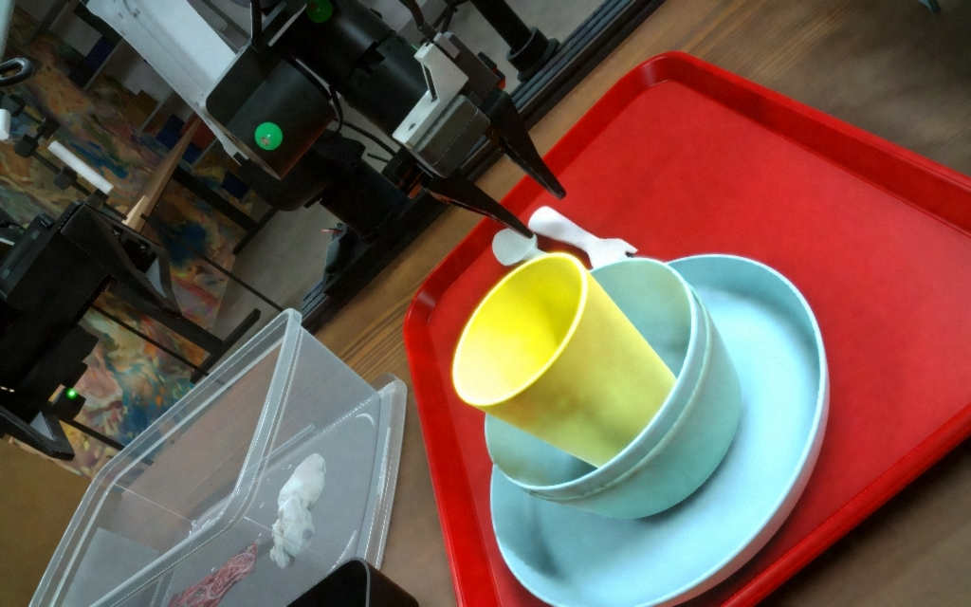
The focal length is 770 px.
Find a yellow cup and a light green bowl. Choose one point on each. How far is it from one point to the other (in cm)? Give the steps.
Yellow cup: pixel (572, 340), depth ~ 29.4 cm
Light green bowl: pixel (685, 469), depth ~ 31.2 cm
Gap in the image plane ~ 7.2 cm
Depth gap = 31.2 - 29.4 = 1.8 cm
Total distance = sqrt(gap in the image plane**2 + depth gap**2) = sqrt(7.2**2 + 1.8**2) = 7.4 cm
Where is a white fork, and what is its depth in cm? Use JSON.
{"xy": [568, 233], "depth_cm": 53.2}
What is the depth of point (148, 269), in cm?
47.3
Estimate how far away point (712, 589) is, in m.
0.304
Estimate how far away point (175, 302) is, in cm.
44.6
